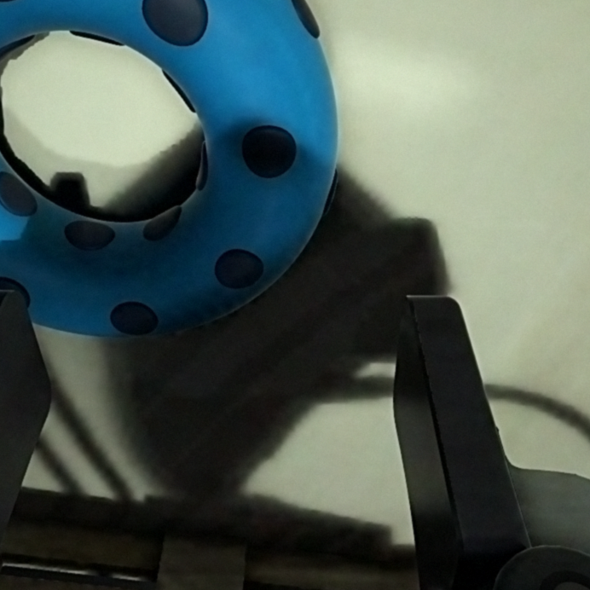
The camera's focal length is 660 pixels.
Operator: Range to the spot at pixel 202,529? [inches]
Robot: 9.7
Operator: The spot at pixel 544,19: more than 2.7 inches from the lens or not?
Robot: Yes.
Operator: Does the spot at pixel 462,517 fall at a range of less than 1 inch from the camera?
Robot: No.
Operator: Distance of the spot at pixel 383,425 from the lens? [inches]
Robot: 8.2
